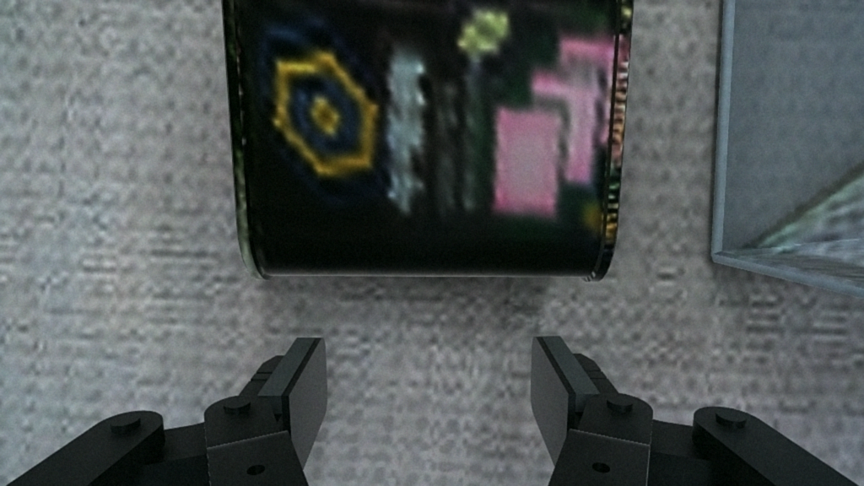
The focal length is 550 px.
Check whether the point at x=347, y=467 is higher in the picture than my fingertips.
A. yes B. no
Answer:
B. no
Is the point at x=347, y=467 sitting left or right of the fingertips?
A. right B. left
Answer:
B. left
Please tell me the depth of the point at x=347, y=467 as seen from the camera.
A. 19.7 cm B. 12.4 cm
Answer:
A. 19.7 cm
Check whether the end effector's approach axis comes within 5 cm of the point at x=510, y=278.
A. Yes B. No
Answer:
A. Yes
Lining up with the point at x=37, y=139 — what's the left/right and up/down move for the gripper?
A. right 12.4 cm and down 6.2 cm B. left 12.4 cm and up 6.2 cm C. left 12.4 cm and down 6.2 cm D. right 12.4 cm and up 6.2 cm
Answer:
B. left 12.4 cm and up 6.2 cm
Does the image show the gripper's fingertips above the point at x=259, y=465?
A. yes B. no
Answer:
A. yes
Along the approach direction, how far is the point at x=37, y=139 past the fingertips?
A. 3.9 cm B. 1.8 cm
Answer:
A. 3.9 cm
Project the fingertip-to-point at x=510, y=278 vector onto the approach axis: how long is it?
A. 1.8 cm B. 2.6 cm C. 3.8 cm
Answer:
C. 3.8 cm
